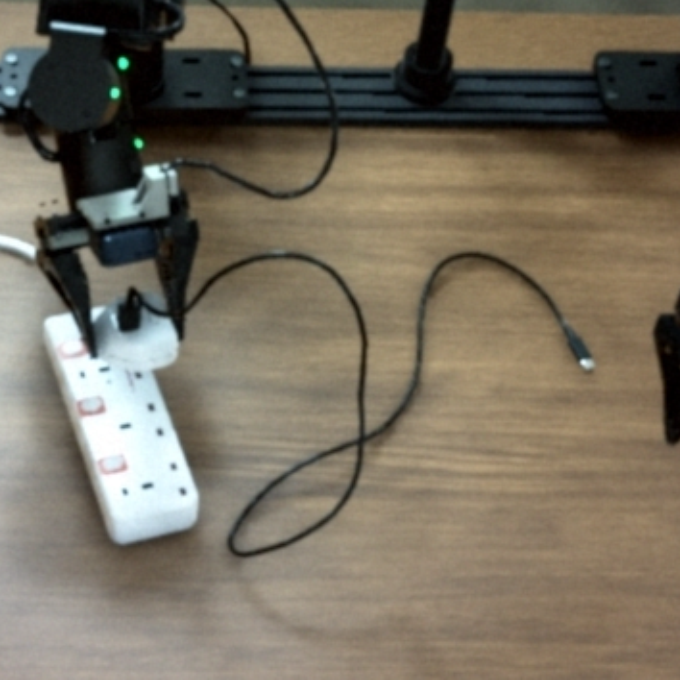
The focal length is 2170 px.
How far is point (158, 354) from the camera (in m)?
1.518
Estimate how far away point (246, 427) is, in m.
1.579
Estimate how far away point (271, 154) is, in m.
1.765
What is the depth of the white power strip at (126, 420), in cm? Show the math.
Real span ≈ 6.6 cm
Opposite edges: (77, 437), (165, 407)
Span in pixels = √((165 - 77)² + (437 - 407)²) = 93 px
Depth = focal length · real span / span in pixels = 2170 · 6.6 / 93 = 154.0 cm
